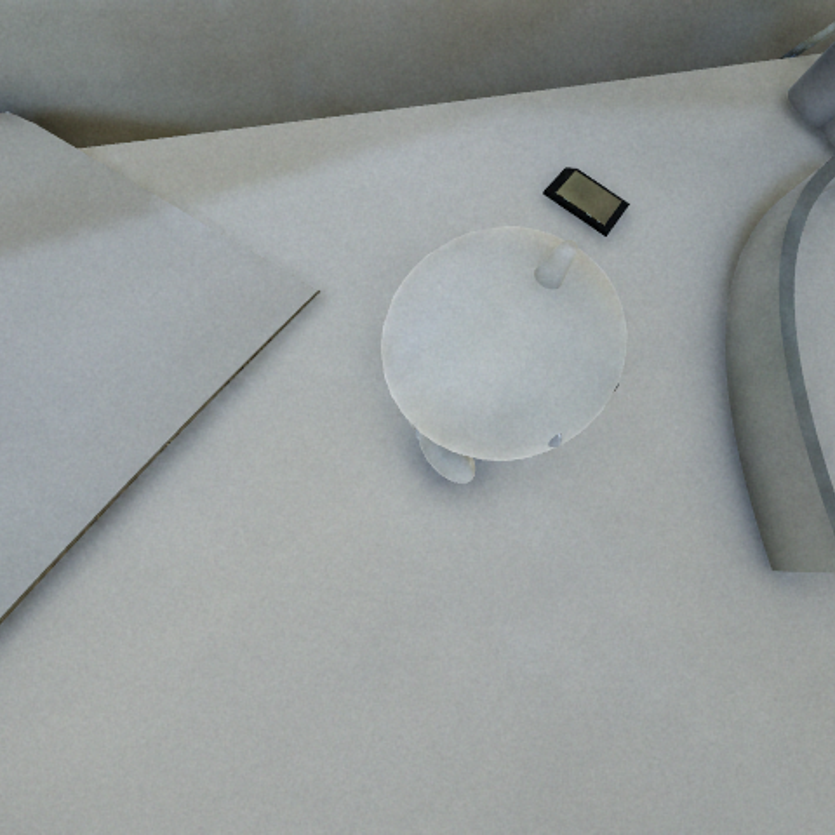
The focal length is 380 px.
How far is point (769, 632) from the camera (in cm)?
10.9
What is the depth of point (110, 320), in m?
0.106
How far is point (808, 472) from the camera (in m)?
0.108
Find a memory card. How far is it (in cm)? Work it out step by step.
Position in the image: (585, 204)
Edge pixels: (554, 178), (618, 220)
Size in the image = √((618 − 554)² + (220 − 178)²) = 77 px
True size ≈ 3.2 cm
Distance = focal length × true size / size in the image = 380 × 3.2 / 77 = 15.8 cm
